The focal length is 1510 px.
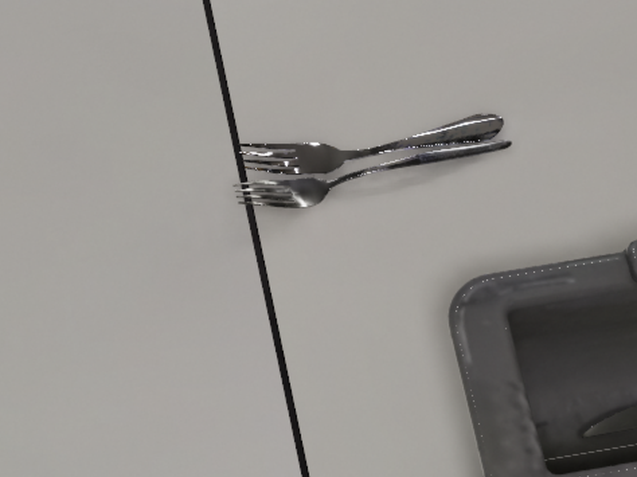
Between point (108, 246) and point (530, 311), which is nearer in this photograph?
point (530, 311)

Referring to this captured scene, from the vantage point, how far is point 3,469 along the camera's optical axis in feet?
3.226

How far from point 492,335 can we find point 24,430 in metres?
0.318

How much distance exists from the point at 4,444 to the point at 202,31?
34.7cm

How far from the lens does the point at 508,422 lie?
884mm

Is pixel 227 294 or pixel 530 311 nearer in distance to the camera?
pixel 530 311

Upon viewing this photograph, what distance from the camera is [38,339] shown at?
40.36 inches

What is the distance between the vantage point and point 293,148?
42.47 inches

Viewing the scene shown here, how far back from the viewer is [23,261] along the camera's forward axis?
1052 millimetres

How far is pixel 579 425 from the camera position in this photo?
38.78 inches

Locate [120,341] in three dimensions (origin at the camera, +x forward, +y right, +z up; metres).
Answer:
(1.023, -0.134, -0.070)

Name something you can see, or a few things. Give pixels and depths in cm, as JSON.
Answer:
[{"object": "fork", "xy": [328, 160], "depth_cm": 108.1}]

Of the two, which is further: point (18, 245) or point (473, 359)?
point (18, 245)

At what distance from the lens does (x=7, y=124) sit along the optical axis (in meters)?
1.104

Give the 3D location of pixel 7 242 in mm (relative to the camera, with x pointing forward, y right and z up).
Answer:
(1059, -219, -3)

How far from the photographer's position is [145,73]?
3.682 ft

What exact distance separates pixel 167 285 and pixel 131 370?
0.218 feet

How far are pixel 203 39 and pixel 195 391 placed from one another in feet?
0.927
